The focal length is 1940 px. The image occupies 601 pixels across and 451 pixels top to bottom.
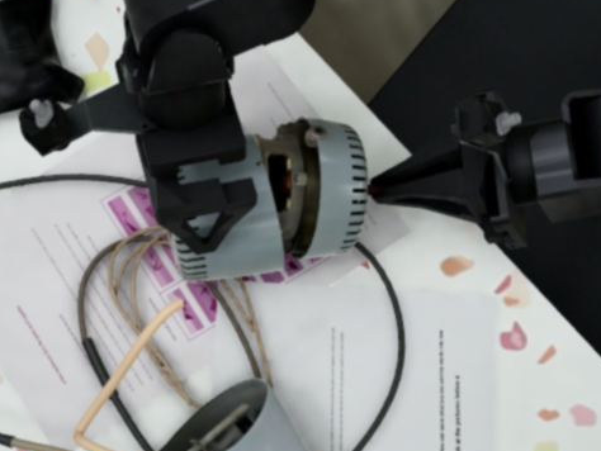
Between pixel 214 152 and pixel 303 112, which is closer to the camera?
pixel 214 152

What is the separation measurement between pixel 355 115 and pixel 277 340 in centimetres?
18.6

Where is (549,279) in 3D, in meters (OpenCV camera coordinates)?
(0.249, 0.054, 1.938)

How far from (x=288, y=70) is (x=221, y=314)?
0.201m

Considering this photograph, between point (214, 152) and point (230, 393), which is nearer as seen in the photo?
point (214, 152)

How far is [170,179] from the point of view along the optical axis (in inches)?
49.35

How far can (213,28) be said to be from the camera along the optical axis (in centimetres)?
118.5

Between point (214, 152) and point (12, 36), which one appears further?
point (12, 36)

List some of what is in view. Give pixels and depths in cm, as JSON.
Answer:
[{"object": "grey fan motor", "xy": [312, 200], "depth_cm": 133.4}]

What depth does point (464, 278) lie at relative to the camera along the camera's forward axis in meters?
1.423

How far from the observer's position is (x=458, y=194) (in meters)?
1.339

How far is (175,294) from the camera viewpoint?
1.405 meters

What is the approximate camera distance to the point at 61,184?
1427 mm

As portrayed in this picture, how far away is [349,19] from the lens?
7.513 ft

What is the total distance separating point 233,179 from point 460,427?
24.4cm

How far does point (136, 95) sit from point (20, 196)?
0.631 feet

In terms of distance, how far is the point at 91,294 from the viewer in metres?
1.401

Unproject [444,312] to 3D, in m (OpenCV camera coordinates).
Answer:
(0.105, 0.063, 1.412)
